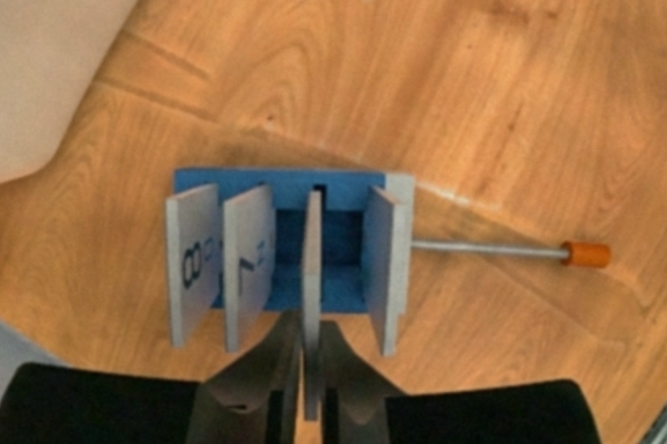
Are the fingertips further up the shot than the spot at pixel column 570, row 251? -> No
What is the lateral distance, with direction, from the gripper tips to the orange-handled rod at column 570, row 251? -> 15.0 cm right
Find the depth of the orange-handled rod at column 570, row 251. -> Roughly 22.9 cm
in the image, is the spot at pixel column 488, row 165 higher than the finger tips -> Yes
